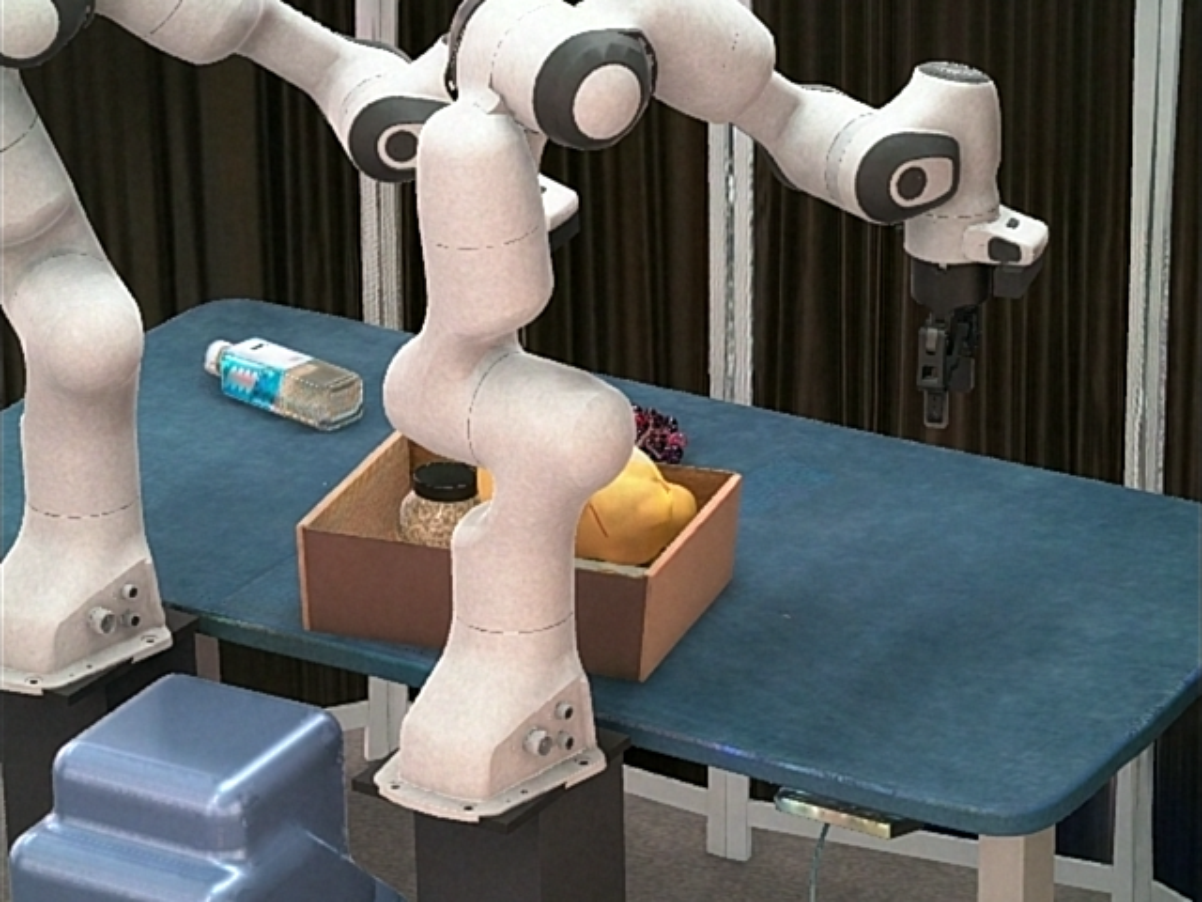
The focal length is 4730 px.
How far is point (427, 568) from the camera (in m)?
4.523
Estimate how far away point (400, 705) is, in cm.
593.6
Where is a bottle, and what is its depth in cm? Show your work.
Position in the image: (260, 373)
Edge pixels: (279, 413), (301, 353)
Span in pixels = sqrt((301 - 279)**2 + (413 - 353)**2) = 64 px
Real span ~ 7.2 cm
Distance = focal length * real span / span in pixels = 4730 * 7.2 / 64 = 532.1 cm
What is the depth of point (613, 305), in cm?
552.9
